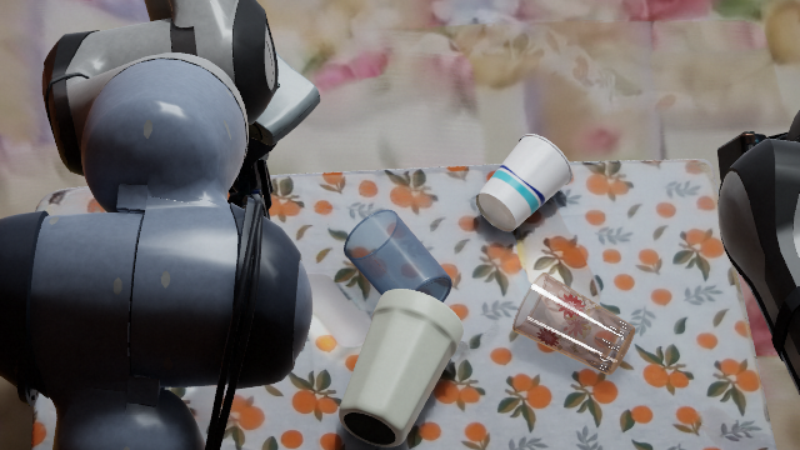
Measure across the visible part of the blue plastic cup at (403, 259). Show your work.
True size ≈ 6.4 cm
Opposite edges: (373, 287), (421, 243)
Size in pixels = √((421 − 373)² + (287 − 243)²) = 65 px
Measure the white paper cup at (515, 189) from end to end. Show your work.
True size ≈ 10.4 cm
Opposite edges: (486, 219), (557, 148)
Size in pixels = √((557 − 486)² + (219 − 148)²) = 100 px
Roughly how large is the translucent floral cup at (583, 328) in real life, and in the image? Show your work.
True size ≈ 11.5 cm
Opposite edges: (523, 298), (627, 350)
Size in pixels = √((627 − 523)² + (350 − 298)²) = 116 px
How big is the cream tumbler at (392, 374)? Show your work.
True size ≈ 15.3 cm
Opposite edges: (360, 439), (432, 296)
Size in pixels = √((432 − 360)² + (439 − 296)²) = 160 px
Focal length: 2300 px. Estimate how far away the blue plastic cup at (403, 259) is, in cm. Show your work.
Depth = focal length × true size ÷ size in pixels = 2300 × 6.4 ÷ 65 = 226.5 cm
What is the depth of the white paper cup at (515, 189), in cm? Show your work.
Depth = focal length × true size ÷ size in pixels = 2300 × 10.4 ÷ 100 = 239.2 cm
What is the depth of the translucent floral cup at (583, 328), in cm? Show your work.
Depth = focal length × true size ÷ size in pixels = 2300 × 11.5 ÷ 116 = 228.0 cm
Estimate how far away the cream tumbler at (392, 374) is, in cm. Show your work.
Depth = focal length × true size ÷ size in pixels = 2300 × 15.3 ÷ 160 = 219.9 cm
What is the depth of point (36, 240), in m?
1.444
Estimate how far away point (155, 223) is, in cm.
146.0
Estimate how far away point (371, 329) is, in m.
2.211
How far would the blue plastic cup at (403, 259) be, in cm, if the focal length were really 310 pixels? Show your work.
Depth = focal length × true size ÷ size in pixels = 310 × 6.4 ÷ 65 = 30.5 cm
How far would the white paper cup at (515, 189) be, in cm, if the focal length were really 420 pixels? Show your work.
Depth = focal length × true size ÷ size in pixels = 420 × 10.4 ÷ 100 = 43.7 cm
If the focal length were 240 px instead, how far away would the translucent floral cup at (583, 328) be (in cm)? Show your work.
Depth = focal length × true size ÷ size in pixels = 240 × 11.5 ÷ 116 = 23.8 cm
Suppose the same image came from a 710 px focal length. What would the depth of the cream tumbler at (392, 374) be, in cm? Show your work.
Depth = focal length × true size ÷ size in pixels = 710 × 15.3 ÷ 160 = 67.9 cm
